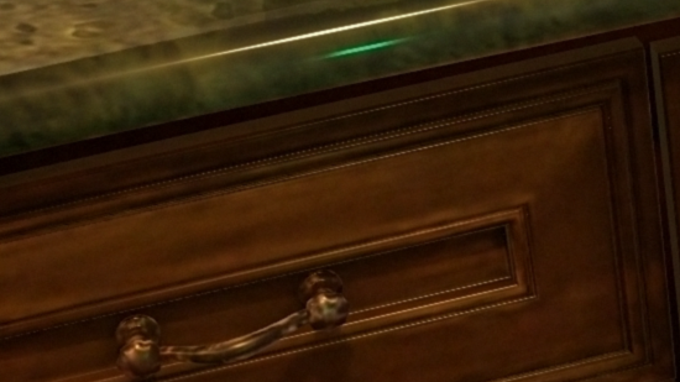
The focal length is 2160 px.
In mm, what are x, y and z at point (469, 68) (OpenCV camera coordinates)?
(52, -49, 865)

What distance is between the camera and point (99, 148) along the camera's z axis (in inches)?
33.69

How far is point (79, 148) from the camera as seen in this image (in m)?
0.854

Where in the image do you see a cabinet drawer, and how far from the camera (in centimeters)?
[469, 287], 89.8 centimeters

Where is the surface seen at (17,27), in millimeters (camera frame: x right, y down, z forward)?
(-126, -64, 853)

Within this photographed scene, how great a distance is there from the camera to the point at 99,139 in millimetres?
854

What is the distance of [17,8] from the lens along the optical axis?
34.30 inches

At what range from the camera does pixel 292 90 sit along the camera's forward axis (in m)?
0.821

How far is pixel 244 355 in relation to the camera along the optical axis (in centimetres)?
85.5

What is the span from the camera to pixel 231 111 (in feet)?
2.813

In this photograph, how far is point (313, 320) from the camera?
0.867m
